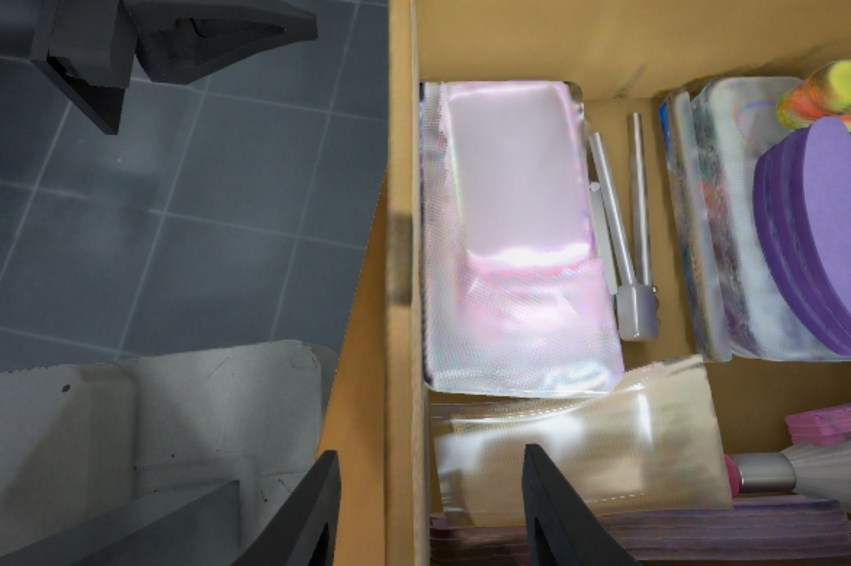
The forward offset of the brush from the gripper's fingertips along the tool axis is 57 mm.
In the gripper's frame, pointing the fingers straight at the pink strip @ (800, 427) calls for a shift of 157 mm to the right and 64 mm down.
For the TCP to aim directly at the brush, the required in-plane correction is 153 mm to the right and 69 mm down.
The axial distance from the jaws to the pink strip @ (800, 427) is 74 mm.
